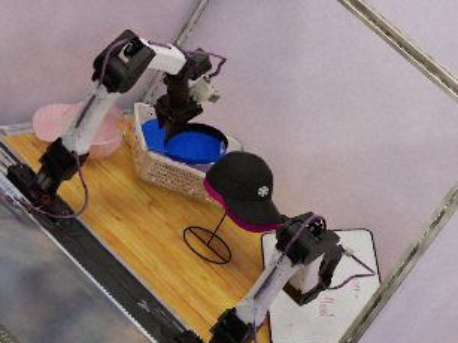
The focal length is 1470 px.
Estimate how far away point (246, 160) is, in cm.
372.5
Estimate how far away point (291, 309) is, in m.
3.729
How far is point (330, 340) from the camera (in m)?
3.648
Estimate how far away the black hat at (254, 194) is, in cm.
383.6
